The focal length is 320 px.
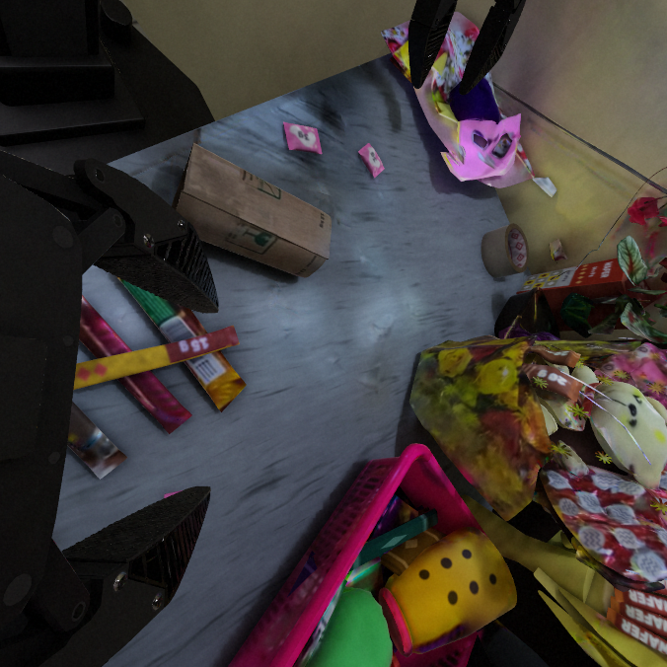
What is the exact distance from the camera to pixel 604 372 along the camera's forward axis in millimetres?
421

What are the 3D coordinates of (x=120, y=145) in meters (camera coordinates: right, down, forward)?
(-0.434, -0.382, 0.675)

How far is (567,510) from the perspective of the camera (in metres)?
0.307

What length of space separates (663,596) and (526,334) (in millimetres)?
361

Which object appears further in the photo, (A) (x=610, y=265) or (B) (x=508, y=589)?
(A) (x=610, y=265)

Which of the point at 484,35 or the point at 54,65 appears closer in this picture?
the point at 484,35

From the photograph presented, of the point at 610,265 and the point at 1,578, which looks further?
the point at 610,265

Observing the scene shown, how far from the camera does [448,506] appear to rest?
1.263ft

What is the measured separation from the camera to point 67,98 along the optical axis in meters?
0.599

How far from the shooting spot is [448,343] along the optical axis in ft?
1.549

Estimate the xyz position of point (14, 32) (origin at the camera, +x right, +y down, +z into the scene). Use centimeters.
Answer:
(-45.3, -42.7, 47.6)

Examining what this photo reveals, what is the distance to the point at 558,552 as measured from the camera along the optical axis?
0.390 meters

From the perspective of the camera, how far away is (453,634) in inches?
12.62

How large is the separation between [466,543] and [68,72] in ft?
3.012

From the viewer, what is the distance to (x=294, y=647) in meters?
0.242

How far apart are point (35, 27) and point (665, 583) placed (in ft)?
3.509

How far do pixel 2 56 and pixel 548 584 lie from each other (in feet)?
3.441

